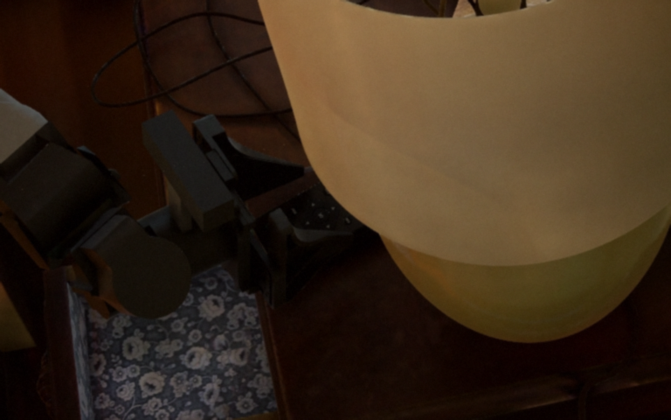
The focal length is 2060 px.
Of the spot at pixel (x=263, y=157) and the black cable near (x=99, y=73), the one farther from the camera is the black cable near (x=99, y=73).
Of the spot at pixel (x=61, y=324) and the spot at pixel (x=417, y=274), the one farther from the camera is the spot at pixel (x=61, y=324).
Seen from the camera, of the spot at pixel (x=198, y=45) and the spot at pixel (x=653, y=407) the further one is the spot at pixel (x=198, y=45).
The depth of the spot at pixel (x=32, y=207) is 1.47m.
The z-distance from the camera to the spot at pixel (x=242, y=63) is 1.87m.
